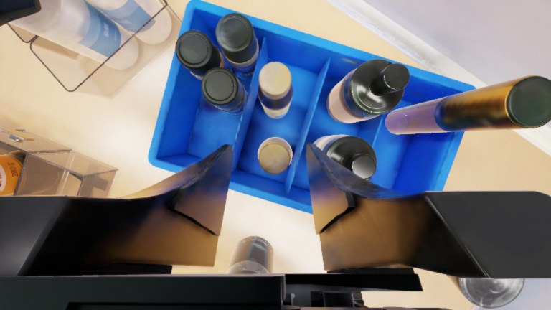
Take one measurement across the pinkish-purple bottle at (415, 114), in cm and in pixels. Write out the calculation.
Real span ≈ 3.5 cm
Edge pixels: (414, 104), (417, 133)
Span in the image = √((417 − 414)² + (133 − 104)²) = 29 px
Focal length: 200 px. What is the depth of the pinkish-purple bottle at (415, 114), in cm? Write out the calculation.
Distance = focal length × real span ÷ span in the image = 200 × 3.5 ÷ 29 = 24.1 cm
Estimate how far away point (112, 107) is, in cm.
32.1
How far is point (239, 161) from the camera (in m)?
0.317
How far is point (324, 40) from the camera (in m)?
0.228
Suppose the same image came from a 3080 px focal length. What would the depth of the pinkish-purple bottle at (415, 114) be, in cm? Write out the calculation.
Distance = focal length × real span ÷ span in the image = 3080 × 3.5 ÷ 29 = 371.7 cm
